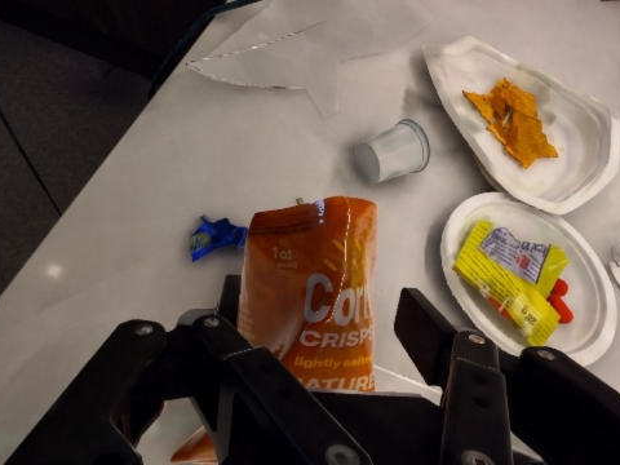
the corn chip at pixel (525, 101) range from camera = 45 centimetres
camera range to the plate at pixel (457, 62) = 45 centimetres
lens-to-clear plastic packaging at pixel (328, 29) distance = 42 centimetres
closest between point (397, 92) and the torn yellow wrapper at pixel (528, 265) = the torn yellow wrapper at pixel (528, 265)
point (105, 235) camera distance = 26 centimetres
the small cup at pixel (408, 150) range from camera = 32 centimetres
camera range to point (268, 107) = 36 centimetres
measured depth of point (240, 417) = 9 centimetres
